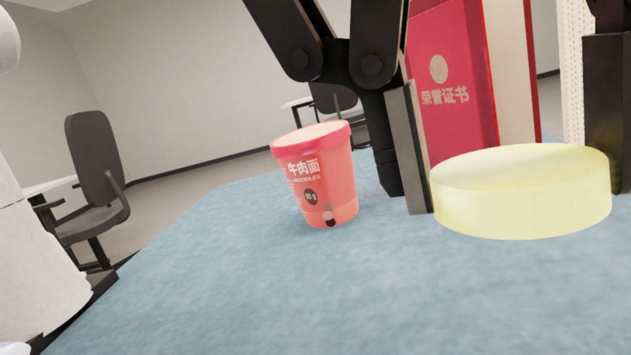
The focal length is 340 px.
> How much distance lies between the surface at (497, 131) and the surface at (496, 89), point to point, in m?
0.105 m.
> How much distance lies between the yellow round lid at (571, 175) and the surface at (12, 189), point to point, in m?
0.491 m.
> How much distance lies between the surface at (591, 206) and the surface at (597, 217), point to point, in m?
0.003 m.
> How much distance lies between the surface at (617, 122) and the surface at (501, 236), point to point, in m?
0.036 m.
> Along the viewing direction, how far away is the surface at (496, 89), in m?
0.433 m.
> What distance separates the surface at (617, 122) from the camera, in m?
0.075 m.
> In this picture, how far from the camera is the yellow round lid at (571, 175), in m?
0.076 m.
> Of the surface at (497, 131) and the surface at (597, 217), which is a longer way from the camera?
The surface at (497, 131).
